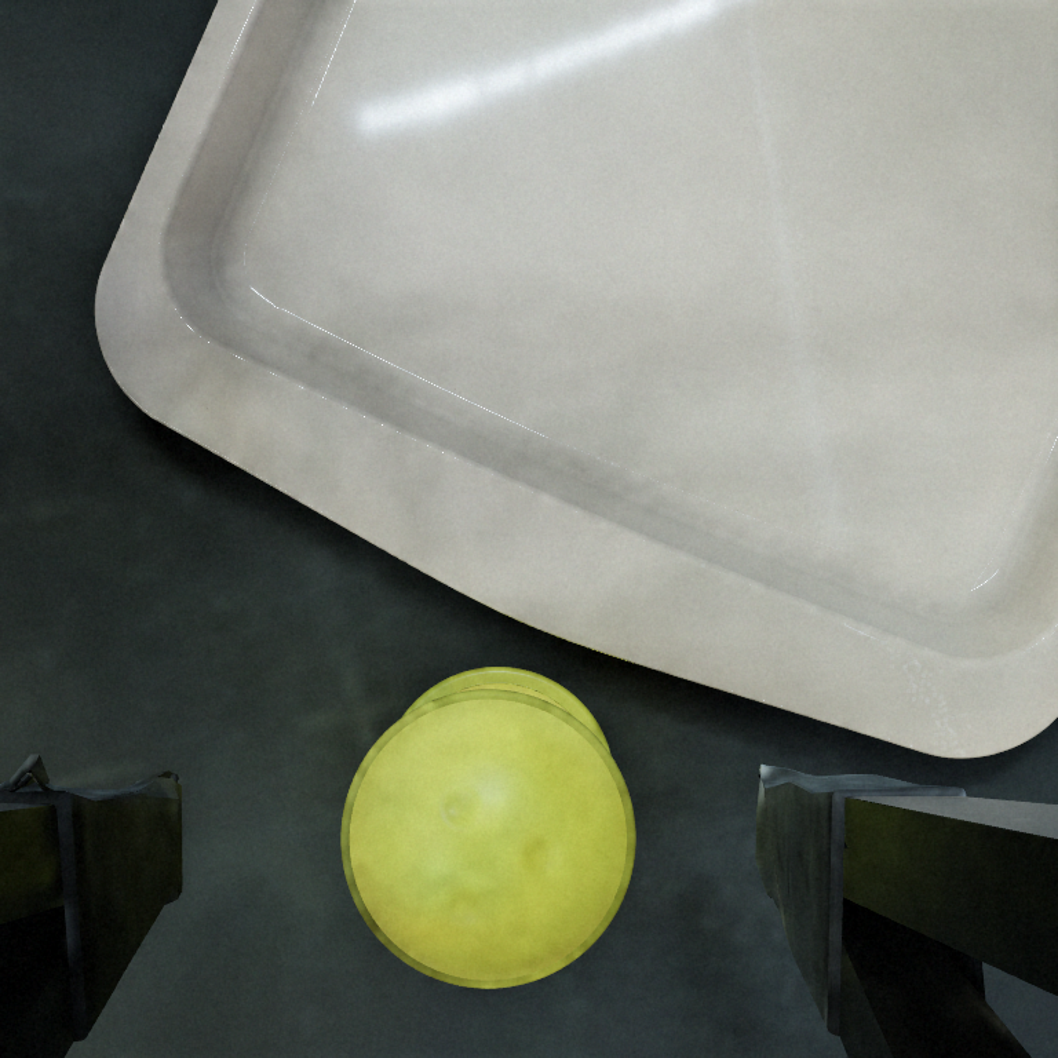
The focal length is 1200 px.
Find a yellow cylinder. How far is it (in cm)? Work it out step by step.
Pixel: (492, 801)
Edges: (382, 943), (599, 727)
Size in pixels = √((599 - 382)² + (943 - 727)²) = 306 px
Real size ≈ 3.4 cm
Depth = focal length × real size / size in pixels = 1200 × 3.4 / 306 = 13.3 cm
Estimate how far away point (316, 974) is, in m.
0.176
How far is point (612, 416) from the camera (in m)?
0.178
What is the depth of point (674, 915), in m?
0.176
